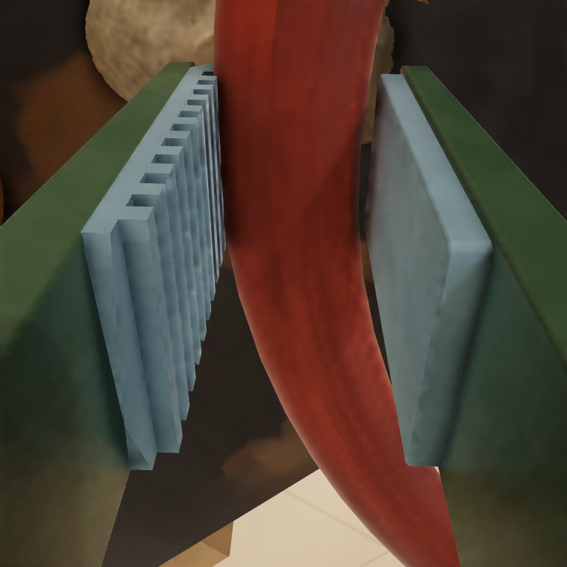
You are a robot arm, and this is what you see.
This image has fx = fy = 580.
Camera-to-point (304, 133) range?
2.8 inches
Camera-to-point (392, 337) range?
2.4 inches
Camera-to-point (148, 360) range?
1.9 inches
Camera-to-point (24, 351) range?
1.2 inches
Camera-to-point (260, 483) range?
12.7 inches
